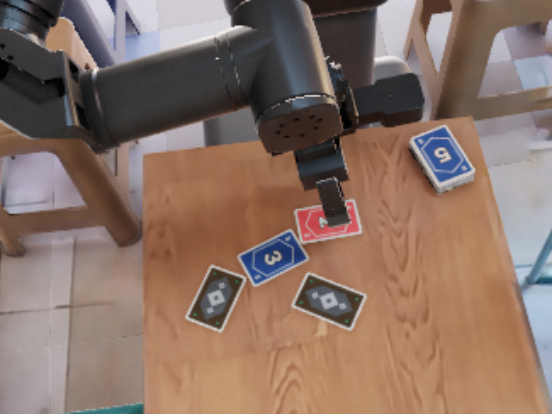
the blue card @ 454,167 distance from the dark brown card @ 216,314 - 374 mm
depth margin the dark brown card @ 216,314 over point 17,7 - 259 mm
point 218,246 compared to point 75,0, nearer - Point 218,246
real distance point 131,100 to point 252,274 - 386 mm
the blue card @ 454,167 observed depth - 1049 mm
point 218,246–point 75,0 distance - 904 mm
